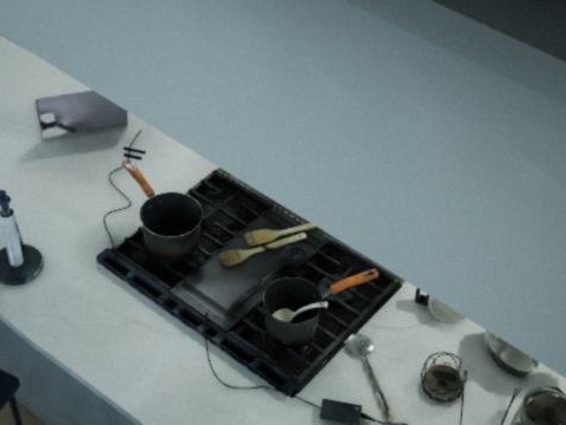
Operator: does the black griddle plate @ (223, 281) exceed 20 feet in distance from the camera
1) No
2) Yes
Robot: 1
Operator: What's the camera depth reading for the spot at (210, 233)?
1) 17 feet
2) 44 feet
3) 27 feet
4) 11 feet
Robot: 4
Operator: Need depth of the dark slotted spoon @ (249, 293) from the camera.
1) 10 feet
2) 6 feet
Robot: 1
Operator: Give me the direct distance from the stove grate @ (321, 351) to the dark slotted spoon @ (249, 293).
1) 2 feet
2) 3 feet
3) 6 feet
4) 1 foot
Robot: 4
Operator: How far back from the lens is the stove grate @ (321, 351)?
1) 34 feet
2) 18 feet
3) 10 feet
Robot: 3
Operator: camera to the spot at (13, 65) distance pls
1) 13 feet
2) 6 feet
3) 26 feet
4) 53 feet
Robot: 1
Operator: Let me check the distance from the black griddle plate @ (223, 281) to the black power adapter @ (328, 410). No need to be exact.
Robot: 2 feet
